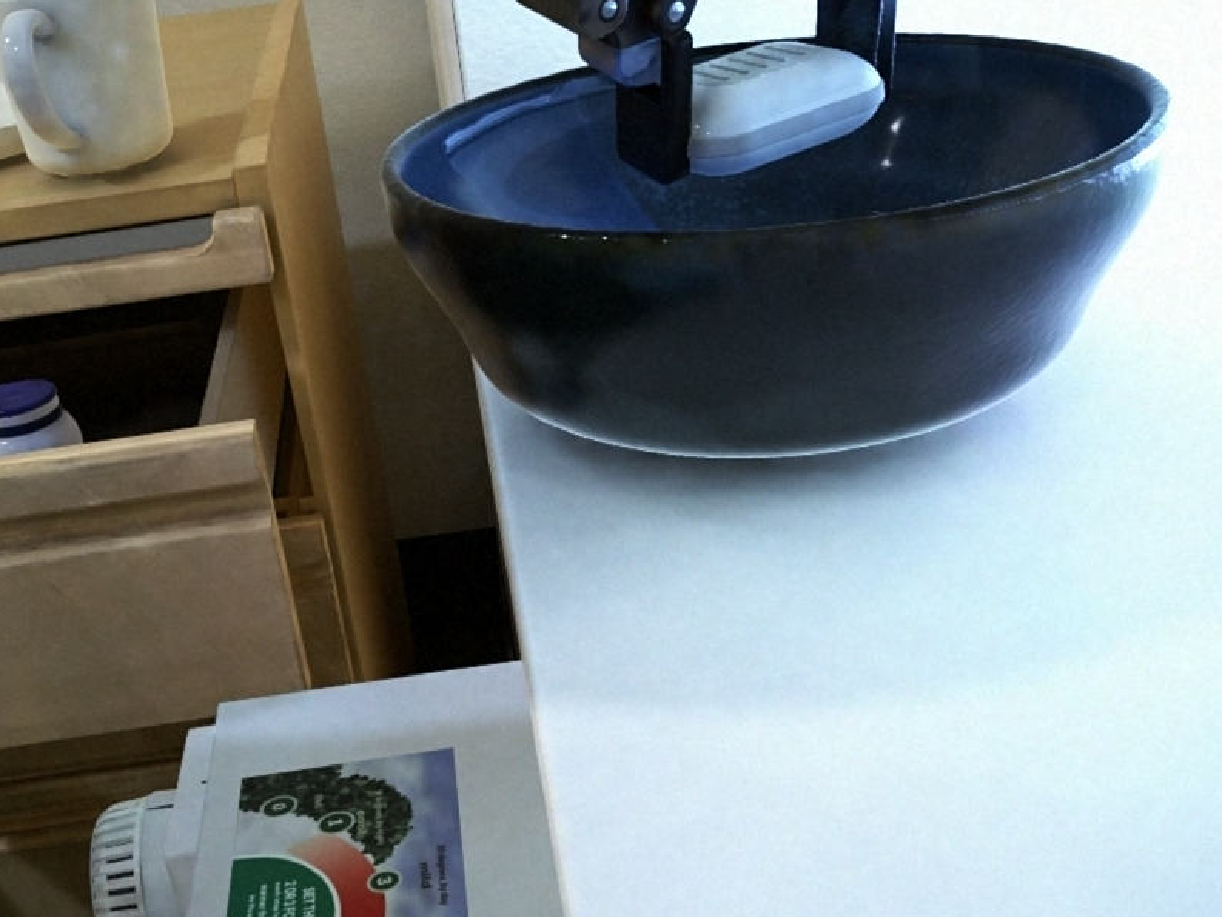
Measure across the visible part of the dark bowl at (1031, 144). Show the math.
True size ~ 15.0 cm
Edges: (427, 288), (1147, 212)
Apparent size = sqrt((1147 - 427)**2 + (288 - 212)**2) = 724 px
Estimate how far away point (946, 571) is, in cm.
31.4
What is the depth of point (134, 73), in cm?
84.0
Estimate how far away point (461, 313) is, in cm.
35.3
